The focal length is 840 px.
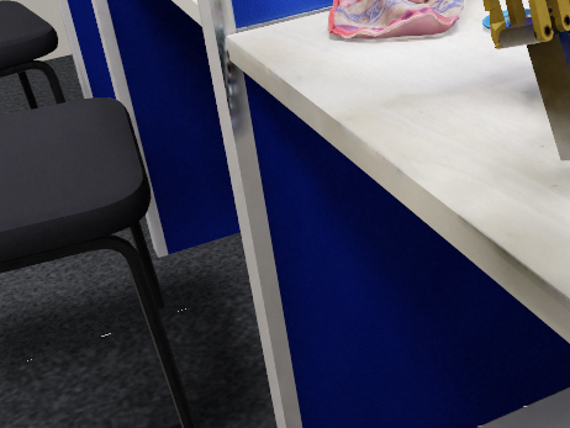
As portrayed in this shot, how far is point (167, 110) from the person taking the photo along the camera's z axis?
5.753ft

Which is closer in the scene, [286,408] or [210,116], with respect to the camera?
[286,408]

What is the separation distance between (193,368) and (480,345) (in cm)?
61.0

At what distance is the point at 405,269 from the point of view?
1.016 meters

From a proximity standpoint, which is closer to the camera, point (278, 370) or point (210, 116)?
point (278, 370)

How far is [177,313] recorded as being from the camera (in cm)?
169.7

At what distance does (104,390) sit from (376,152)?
1.111 m

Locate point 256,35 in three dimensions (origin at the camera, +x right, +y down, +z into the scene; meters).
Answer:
(-0.027, -0.169, 0.791)

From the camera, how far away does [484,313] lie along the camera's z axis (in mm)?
1102

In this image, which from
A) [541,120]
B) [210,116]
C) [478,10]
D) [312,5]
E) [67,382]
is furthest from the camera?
[210,116]

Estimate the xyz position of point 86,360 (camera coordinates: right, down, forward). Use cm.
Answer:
(-37.6, 27.9, 160.5)

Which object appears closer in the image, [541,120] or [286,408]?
[541,120]

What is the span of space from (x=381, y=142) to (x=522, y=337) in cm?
69.0

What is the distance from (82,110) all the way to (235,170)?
64.6cm

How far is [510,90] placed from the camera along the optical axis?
23.67 inches

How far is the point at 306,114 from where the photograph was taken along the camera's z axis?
65.1 cm

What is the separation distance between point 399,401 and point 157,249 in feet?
2.967

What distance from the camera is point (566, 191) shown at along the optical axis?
0.467m

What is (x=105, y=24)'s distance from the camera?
163.1 cm

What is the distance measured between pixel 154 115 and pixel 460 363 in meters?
0.902

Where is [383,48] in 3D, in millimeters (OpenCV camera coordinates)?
(84, -142, 713)

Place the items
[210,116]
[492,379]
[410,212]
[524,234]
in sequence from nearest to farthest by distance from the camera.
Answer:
[524,234]
[410,212]
[492,379]
[210,116]

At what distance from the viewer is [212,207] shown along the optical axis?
74.46 inches
